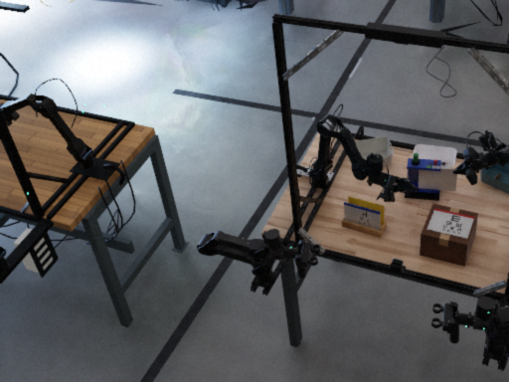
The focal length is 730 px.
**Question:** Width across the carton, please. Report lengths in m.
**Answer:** Around 0.21 m across.

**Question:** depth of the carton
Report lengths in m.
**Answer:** Estimated at 2.90 m.

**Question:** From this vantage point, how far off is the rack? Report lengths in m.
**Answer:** Roughly 3.07 m from the viewpoint.

